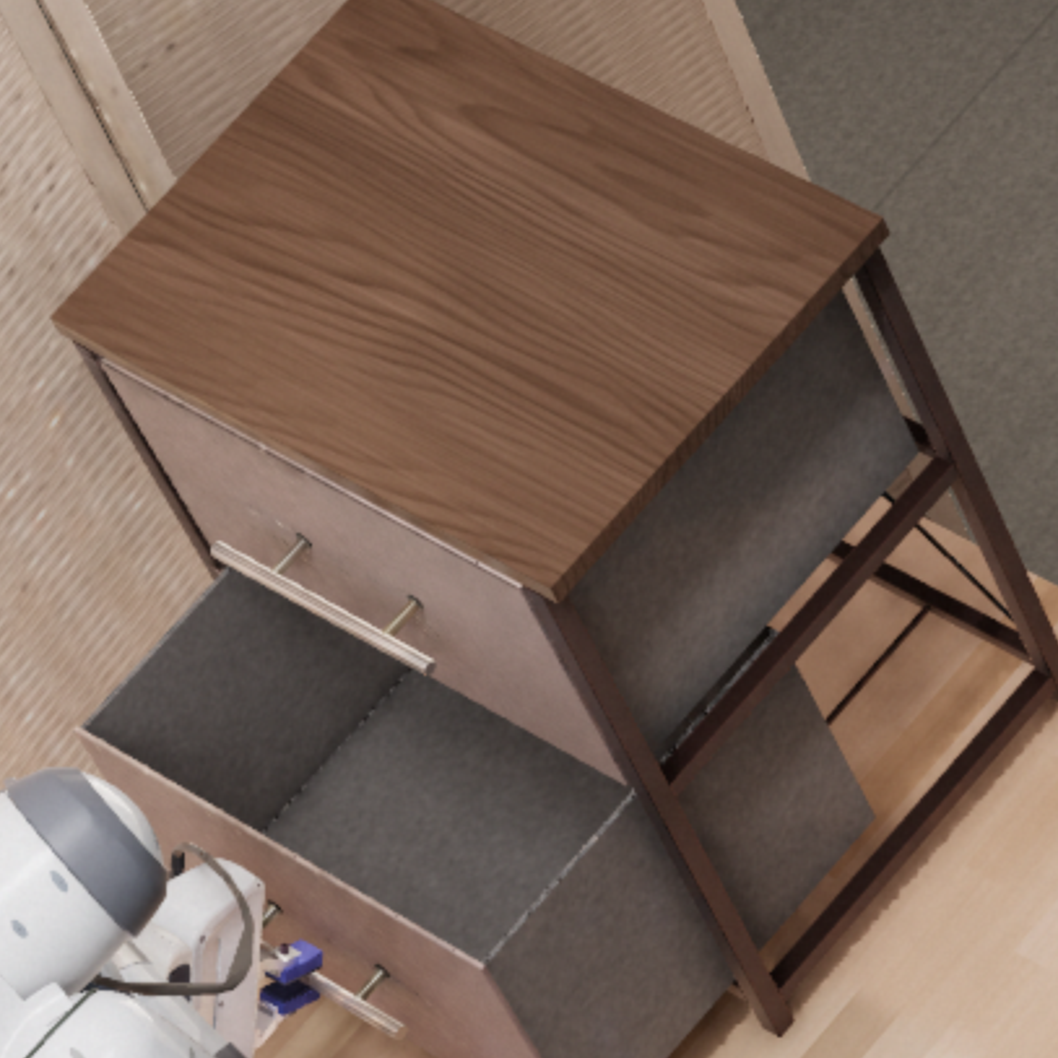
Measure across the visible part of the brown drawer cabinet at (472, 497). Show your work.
Real span ≈ 61.9 cm
Opposite edges: (145, 215), (901, 867)
Apparent span = sqrt((901 - 145)^2 + (867 - 215)^2) = 998 px
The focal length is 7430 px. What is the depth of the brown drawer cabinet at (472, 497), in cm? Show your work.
Depth = focal length * real span / apparent span = 7430 * 61.9 / 998 = 460.8 cm
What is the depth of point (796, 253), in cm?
430.7
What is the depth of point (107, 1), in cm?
454.8
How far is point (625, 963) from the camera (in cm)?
446.7
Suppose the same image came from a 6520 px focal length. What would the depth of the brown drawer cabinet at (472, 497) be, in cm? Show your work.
Depth = focal length * real span / apparent span = 6520 * 61.9 / 998 = 404.4 cm
